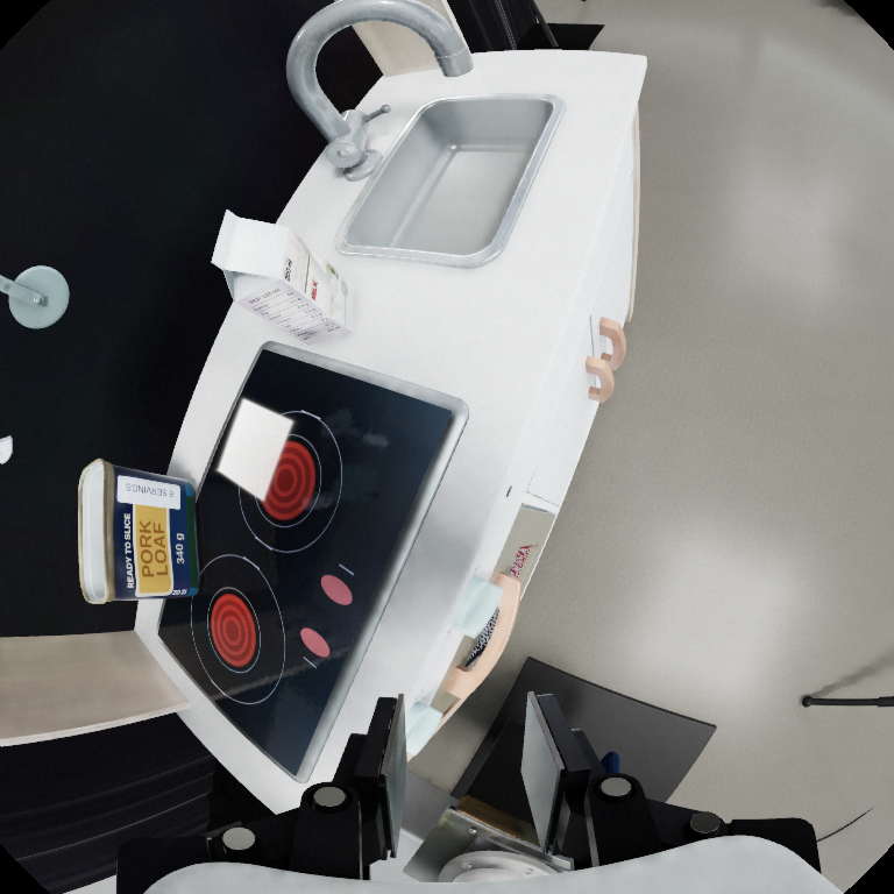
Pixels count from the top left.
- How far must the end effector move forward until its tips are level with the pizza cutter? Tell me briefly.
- 2.4 cm more.
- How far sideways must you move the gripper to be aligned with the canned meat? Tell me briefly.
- From here, 21.7 cm left.
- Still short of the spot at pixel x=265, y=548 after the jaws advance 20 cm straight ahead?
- Nope.
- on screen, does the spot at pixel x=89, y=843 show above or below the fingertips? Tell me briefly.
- In the image, the spot at pixel x=89, y=843 is below the fingertips.
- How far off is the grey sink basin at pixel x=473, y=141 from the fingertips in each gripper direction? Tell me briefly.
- Estimate: 1.9 cm right, 39.4 cm up and 18.1 cm forward.
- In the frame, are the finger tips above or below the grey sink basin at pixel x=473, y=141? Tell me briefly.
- The finger tips appear below the grey sink basin at pixel x=473, y=141 in the frame.
